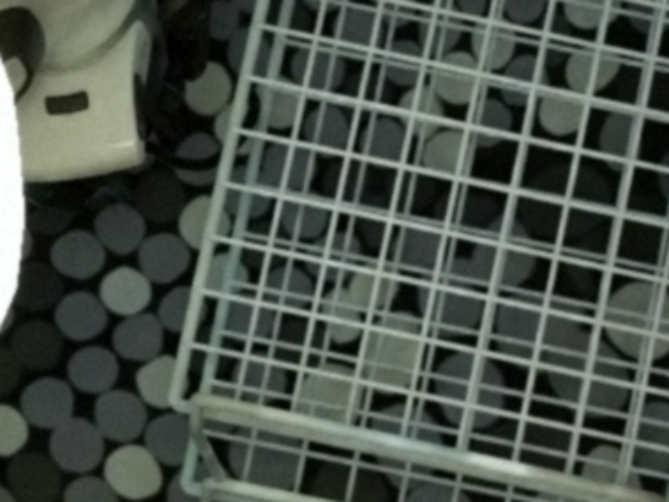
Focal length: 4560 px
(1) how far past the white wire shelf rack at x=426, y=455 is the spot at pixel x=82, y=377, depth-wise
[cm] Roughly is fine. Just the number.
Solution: 38
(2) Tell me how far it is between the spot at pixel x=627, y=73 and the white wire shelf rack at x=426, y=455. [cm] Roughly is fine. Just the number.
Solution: 47
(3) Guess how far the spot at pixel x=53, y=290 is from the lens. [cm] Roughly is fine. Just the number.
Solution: 255
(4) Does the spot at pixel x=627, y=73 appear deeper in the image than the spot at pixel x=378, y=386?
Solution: yes
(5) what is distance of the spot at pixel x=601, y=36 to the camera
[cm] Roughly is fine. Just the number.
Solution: 222
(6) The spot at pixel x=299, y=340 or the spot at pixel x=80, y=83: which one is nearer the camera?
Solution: spot at pixel x=80, y=83
